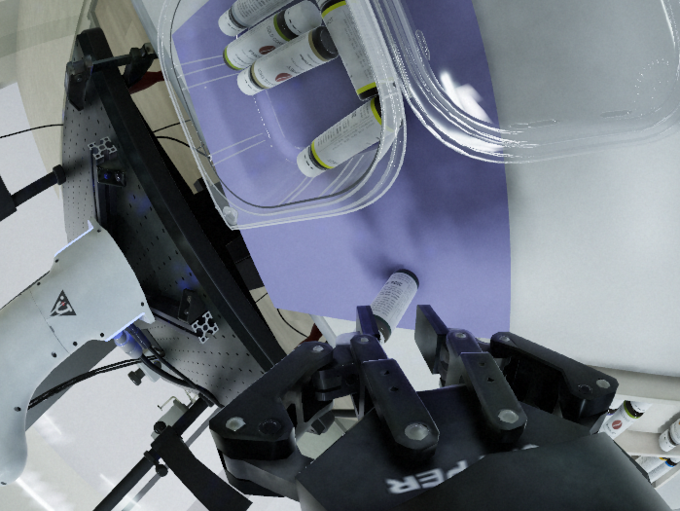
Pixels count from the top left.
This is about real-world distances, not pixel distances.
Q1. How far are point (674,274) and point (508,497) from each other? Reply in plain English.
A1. Point (508,497) lies at a distance from point (674,274) of about 22.0 cm.

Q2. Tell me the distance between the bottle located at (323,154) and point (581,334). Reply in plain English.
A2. As the crow flies, the bottle located at (323,154) to point (581,334) is 22.9 cm.

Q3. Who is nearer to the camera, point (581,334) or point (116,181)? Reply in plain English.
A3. Comparing point (581,334) with point (116,181), the nearer to the camera is point (581,334).

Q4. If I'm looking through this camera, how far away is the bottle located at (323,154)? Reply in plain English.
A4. From the viewpoint of this photo, the bottle located at (323,154) is 19.9 cm away.

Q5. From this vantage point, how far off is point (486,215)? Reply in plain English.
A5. Point (486,215) lies at roughly 18.9 cm from the camera.

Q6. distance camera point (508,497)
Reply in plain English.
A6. The camera's distance to point (508,497) comes out to 3.1 cm.

